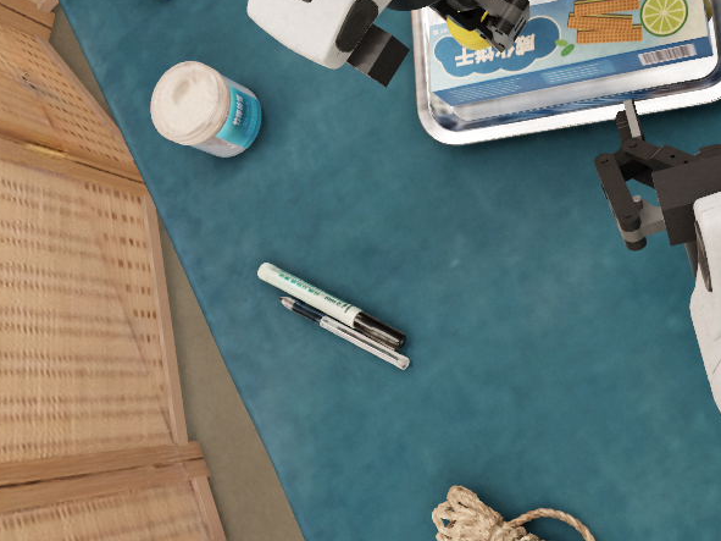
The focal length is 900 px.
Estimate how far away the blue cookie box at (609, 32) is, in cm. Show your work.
Real size ≈ 21.2 cm
Edge pixels: (430, 67), (713, 12)
Size in the image = √((713 - 430)² + (67 - 12)²) = 288 px
Depth = focal length × real size / size in the image = 900 × 21.2 / 288 = 66.2 cm
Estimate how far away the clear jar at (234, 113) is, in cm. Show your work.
Real size ≈ 6.8 cm
Edge pixels: (217, 156), (246, 87)
Size in the image = √((246 - 217)² + (156 - 87)²) = 75 px
Depth = focal length × real size / size in the image = 900 × 6.8 / 75 = 81.6 cm
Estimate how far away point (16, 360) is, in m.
1.32
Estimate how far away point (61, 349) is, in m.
1.41
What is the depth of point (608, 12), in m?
0.67
